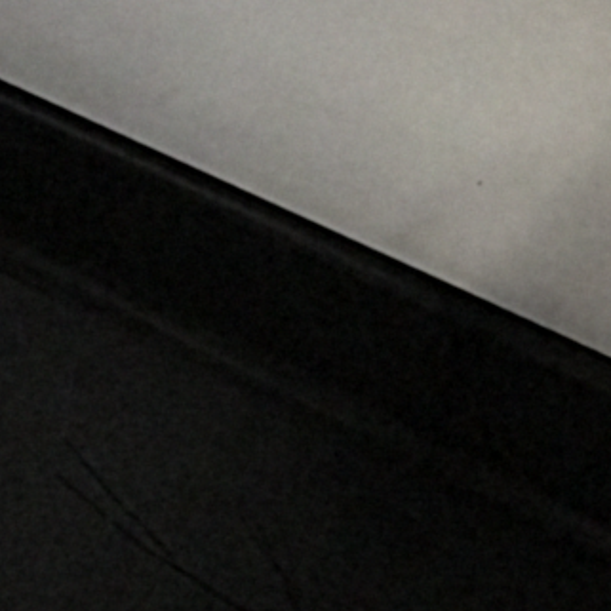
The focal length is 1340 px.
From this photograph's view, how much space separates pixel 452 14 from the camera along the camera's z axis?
0.943 feet

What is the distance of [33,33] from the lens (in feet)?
0.972

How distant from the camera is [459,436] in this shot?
0.211 meters

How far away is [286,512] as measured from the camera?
211mm

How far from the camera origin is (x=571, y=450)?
19.9 centimetres

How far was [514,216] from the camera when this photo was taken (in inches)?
9.75

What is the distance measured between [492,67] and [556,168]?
3.2 centimetres

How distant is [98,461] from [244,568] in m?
0.032

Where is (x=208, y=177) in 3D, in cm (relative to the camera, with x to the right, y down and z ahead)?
(-1.6, -2.1, 22.6)

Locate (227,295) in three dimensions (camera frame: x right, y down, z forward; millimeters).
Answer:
(-13, -2, 229)

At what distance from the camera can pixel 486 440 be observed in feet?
0.682

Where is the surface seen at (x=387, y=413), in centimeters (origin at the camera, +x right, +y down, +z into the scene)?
(1.3, 1.8, 21.8)

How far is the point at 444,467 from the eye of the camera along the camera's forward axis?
0.212 meters

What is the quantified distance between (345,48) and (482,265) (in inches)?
2.67

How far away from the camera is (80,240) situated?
24.5 centimetres
